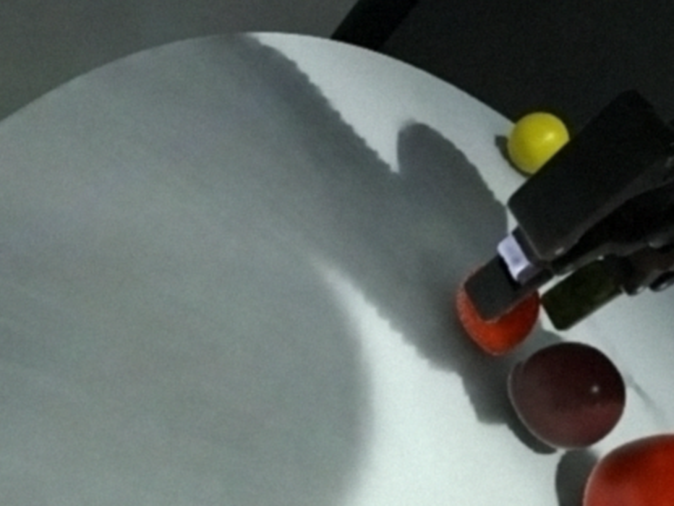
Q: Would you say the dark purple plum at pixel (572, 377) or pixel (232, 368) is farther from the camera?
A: The dark purple plum at pixel (572, 377).
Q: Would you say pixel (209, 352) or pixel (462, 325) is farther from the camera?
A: Pixel (462, 325).
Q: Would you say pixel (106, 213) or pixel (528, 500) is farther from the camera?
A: Pixel (528, 500).
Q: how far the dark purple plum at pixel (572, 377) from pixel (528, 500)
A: About 2.2 inches.
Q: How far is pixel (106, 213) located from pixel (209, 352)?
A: About 2.2 inches.
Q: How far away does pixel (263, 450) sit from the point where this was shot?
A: About 7.0 inches.
